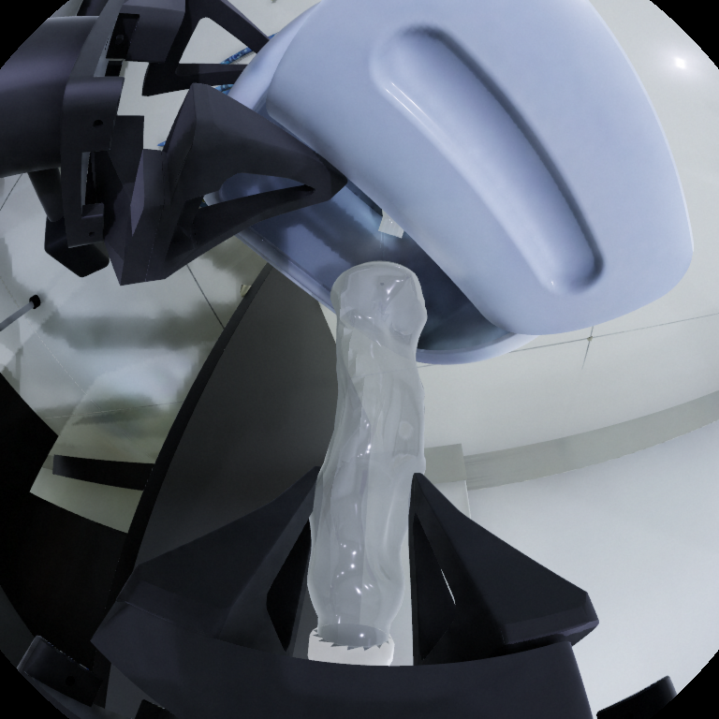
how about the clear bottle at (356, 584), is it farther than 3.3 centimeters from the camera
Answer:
Yes.
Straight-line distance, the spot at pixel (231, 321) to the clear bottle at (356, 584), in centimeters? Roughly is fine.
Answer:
22
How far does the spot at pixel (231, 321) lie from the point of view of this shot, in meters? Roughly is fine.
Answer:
0.25
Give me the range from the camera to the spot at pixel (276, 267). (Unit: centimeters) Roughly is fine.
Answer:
17
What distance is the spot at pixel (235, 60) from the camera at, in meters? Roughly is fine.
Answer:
0.22
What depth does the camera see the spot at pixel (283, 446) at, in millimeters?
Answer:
278
